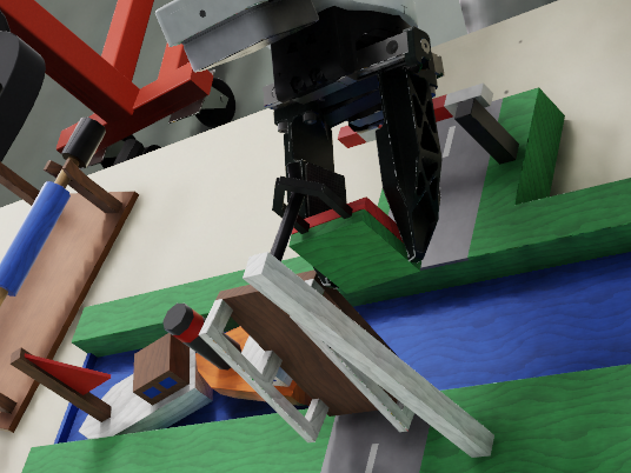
**Question:** Can you tell how far the yacht seen at (152, 387) is from the camera, in m? Reply in plain English.
**Answer:** Depth: 0.773 metres.

**Question:** Which is the far one, the spot at pixel (319, 75) or the boat hook seen at (39, 213)? Reply in plain English.
**Answer:** It would be the boat hook seen at (39, 213).

**Question:** Give the depth of the spot at pixel (168, 402) relative to the camera. Report lengths in m. Reply in plain English.
**Answer:** The spot at pixel (168, 402) sits about 0.775 metres away.

**Question:** Work out which of the spot at pixel (424, 27) and the spot at pixel (556, 265) is closer to the camera. Reply in plain English.
**Answer:** The spot at pixel (556, 265).

**Question:** For the spot at pixel (287, 124) and the spot at pixel (61, 51), whose distance to the camera is larger? Reply in plain English.
**Answer:** The spot at pixel (61, 51) is farther.

**Question:** How far off is the spot at pixel (205, 313) from whoever took this picture, in m? Reply in plain English.
**Answer:** It's roughly 0.796 metres from the lens.

